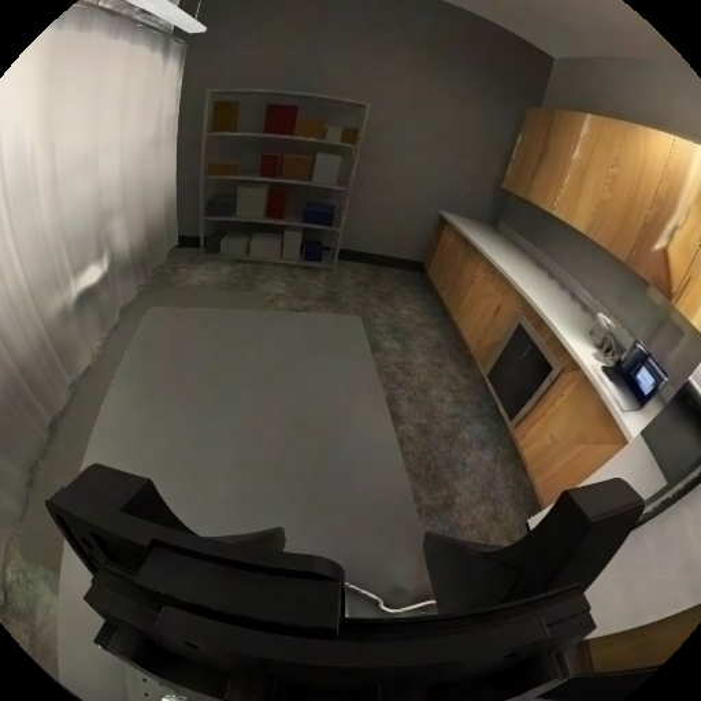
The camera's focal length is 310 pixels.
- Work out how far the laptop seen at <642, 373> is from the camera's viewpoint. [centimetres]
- It's 112.2 centimetres away.
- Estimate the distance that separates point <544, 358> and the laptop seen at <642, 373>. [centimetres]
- 65.3 centimetres or so.
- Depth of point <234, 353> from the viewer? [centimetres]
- The depth is 67.6 centimetres.
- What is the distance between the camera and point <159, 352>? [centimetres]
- Maybe 62.7 centimetres.
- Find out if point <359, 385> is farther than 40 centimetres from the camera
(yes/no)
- yes
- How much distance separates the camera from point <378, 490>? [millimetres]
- It's 499 millimetres away.
